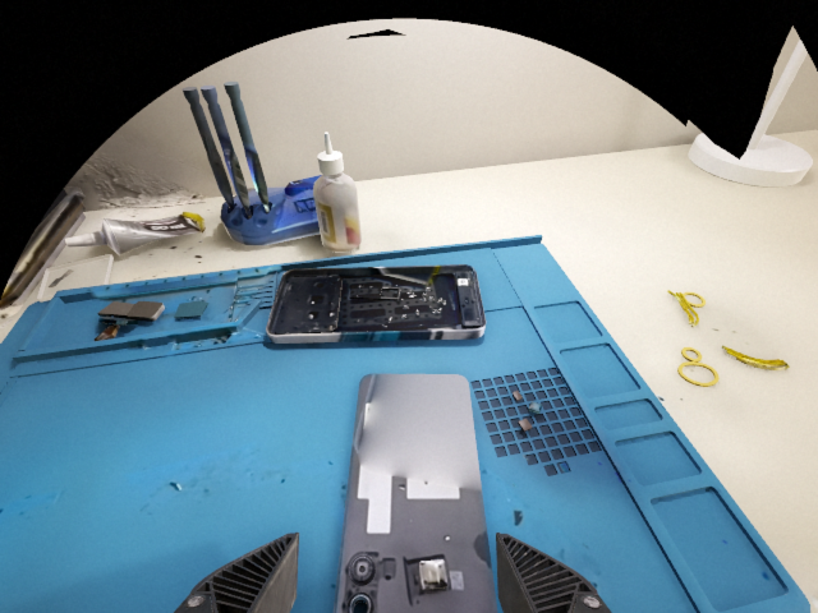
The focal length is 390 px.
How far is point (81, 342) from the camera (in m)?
0.289
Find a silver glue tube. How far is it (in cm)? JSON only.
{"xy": [127, 240], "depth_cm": 35.2}
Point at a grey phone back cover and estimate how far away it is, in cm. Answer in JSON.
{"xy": [407, 556], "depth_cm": 18.8}
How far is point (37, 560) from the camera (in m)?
0.191
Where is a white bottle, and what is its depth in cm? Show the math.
Location: (339, 220)
Edge pixels: (333, 174), (341, 252)
Size in pixels = sqrt((341 - 333)^2 + (252 - 174)^2) = 78 px
True size: about 7.0 cm
Depth = focal length * true size / size in pixels = 390 * 7.0 / 78 = 35.0 cm
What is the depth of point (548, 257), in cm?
35.6
